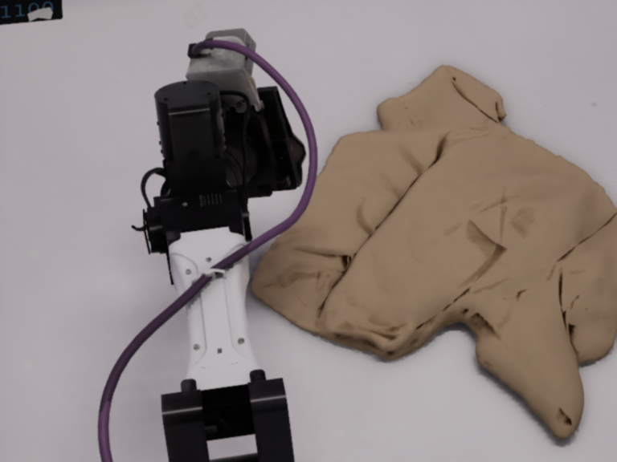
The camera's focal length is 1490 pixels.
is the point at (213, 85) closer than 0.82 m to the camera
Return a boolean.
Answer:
False
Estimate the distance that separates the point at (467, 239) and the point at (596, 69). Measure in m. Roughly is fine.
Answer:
0.3 m
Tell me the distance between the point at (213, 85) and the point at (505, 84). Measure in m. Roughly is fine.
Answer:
0.5 m
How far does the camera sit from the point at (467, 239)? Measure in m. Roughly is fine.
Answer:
1.6 m
